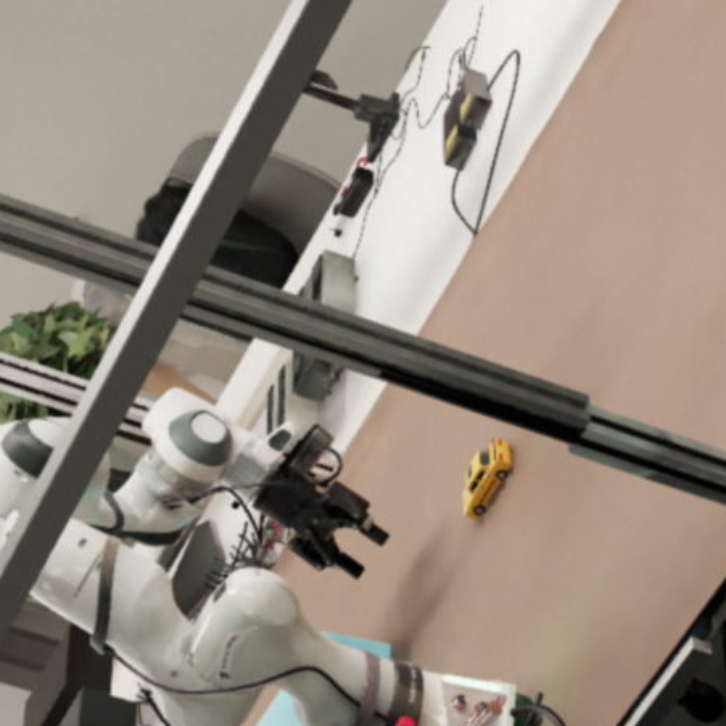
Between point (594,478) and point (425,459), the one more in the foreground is point (594,478).
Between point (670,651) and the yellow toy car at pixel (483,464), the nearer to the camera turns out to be point (670,651).
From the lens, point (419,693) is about 12.9ft away.
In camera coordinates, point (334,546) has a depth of 14.6ft.
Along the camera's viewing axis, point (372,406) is 16.4ft out.
